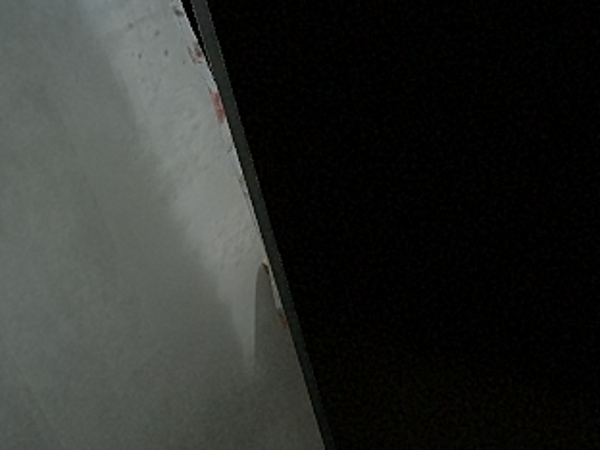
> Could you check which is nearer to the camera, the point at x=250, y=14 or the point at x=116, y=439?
The point at x=250, y=14.
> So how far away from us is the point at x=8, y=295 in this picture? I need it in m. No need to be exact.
About 1.3 metres.
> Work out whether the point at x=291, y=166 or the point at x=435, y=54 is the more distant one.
The point at x=291, y=166.
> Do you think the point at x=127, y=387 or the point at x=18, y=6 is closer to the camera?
The point at x=18, y=6.
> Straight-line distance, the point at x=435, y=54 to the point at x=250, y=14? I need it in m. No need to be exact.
About 0.3 metres.
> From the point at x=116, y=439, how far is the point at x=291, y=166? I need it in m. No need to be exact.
About 0.6 metres.
